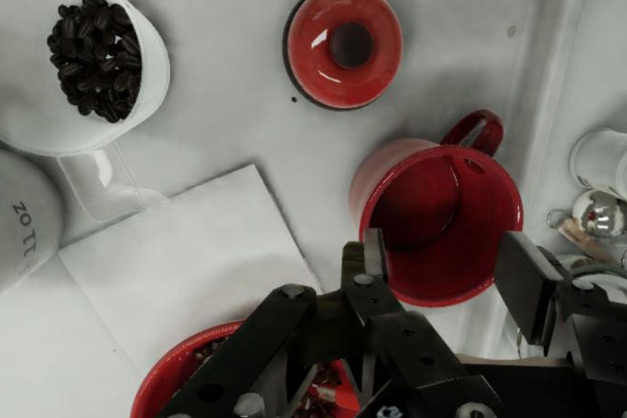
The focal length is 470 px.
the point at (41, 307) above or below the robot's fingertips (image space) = below
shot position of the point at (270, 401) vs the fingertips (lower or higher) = lower
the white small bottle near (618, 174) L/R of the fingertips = right
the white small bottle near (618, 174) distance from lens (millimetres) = 290
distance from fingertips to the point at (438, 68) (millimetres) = 176
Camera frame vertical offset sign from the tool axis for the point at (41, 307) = down
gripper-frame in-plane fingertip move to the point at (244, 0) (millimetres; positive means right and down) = [-94, -89]
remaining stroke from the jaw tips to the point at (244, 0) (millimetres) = 153
